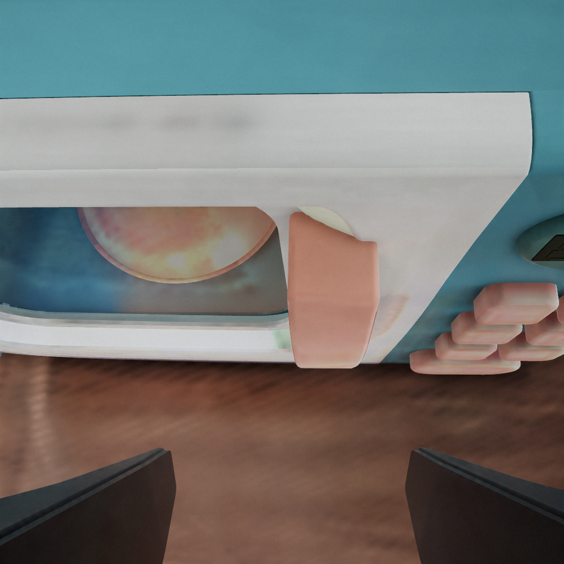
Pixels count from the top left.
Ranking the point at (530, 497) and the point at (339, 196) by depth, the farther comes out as the point at (339, 196).
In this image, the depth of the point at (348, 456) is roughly 215 millimetres.
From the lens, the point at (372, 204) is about 96 millimetres away.
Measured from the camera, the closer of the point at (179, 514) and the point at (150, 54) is the point at (150, 54).
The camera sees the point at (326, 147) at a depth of 86 millimetres.
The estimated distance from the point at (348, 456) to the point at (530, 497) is 159 millimetres.
